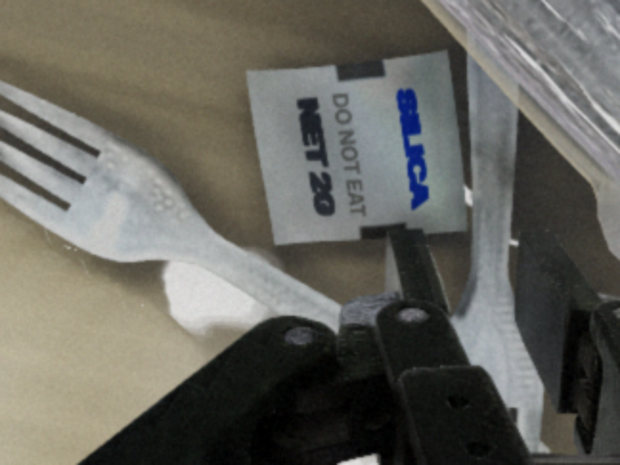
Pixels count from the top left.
the fork at (155, 213) depth - 0.170 metres
lateral correction for the fork at (155, 213) - Left by 0.069 metres
alignment offset from the tool axis to the small white packet - Left by 0.015 metres / up by 0.028 metres
end effector advance needed to reach the small white packet - 0.008 metres
claw tip to the surface at (27, 167) distance - 0.100 metres
range to the surface at (66, 199) - 0.170 metres
gripper advance to level with the surface at (420, 163) - 0.007 metres
